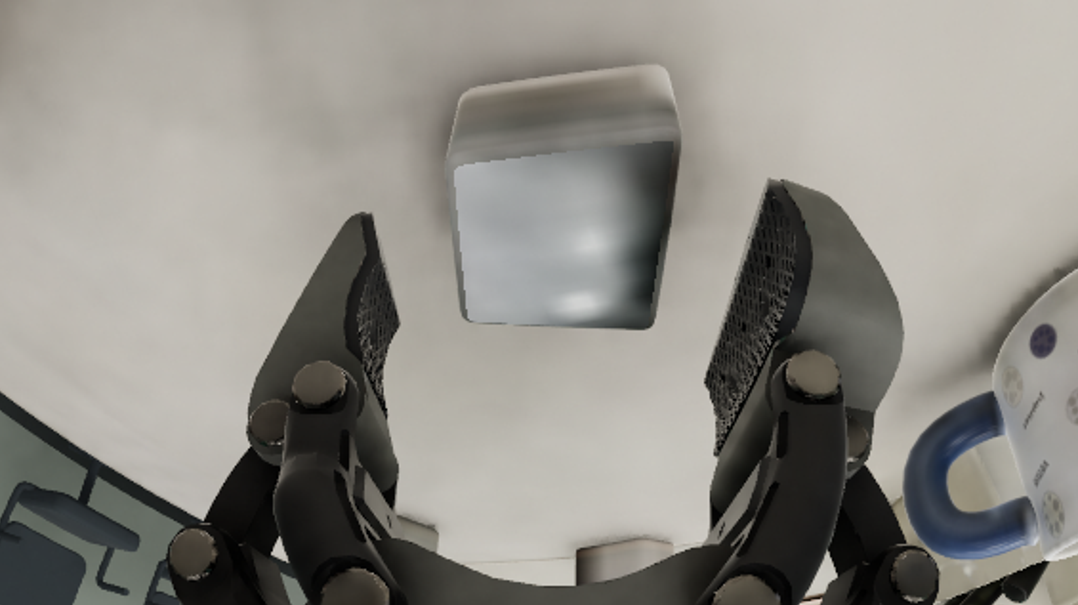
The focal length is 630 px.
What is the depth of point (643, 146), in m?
0.104
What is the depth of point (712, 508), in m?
0.106
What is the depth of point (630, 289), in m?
0.132
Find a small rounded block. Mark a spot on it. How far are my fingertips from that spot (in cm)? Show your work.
Where the fingertips would meet: at (563, 215), depth: about 13.2 cm
Small rounded block: at (523, 208), depth: about 11.6 cm
Ahead = object depth - fingertip depth = 11.6 - 13.2 = -1.6 cm
Right of the fingertips: about -0.8 cm
Down from the fingertips: about -0.1 cm
Straight-line distance = sqrt(ahead^2 + right^2 + down^2) = sqrt((-1.6)^2 + (-0.8)^2 + (-0.1)^2) = 1.8 cm
